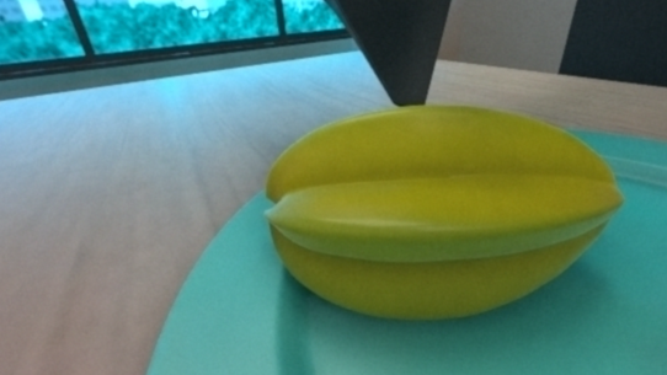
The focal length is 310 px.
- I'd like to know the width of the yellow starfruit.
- around 2.2 in
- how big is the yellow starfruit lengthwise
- around 3.2 in
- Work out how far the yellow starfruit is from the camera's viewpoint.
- around 2.7 in
